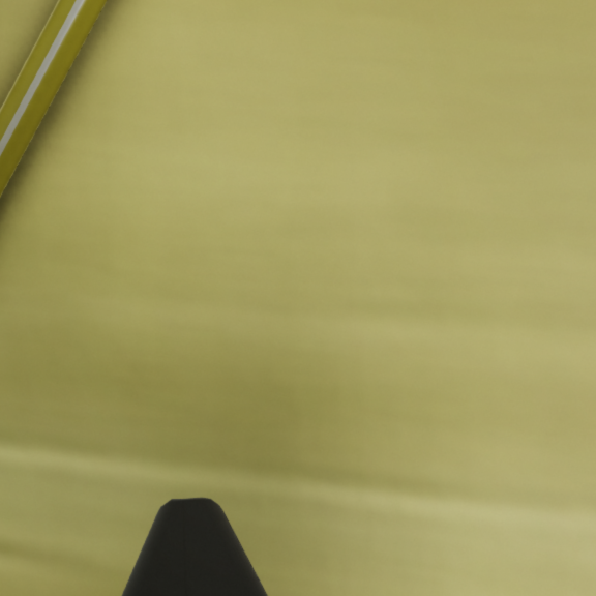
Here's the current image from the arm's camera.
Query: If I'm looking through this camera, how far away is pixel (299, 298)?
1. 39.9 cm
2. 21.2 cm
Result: 2. 21.2 cm
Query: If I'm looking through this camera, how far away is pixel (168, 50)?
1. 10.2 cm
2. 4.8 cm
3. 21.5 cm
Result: 3. 21.5 cm
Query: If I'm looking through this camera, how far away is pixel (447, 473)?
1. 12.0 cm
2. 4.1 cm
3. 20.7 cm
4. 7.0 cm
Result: 3. 20.7 cm
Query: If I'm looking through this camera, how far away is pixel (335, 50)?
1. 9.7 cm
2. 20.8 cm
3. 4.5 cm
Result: 2. 20.8 cm
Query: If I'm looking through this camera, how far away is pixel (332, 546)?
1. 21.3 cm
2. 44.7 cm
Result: 1. 21.3 cm
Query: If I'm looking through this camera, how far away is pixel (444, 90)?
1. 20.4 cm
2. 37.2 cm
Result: 1. 20.4 cm
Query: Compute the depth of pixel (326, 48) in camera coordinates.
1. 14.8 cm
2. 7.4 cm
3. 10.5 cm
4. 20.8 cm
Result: 4. 20.8 cm
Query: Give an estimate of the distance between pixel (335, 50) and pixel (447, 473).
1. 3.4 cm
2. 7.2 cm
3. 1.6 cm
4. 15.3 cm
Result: 2. 7.2 cm
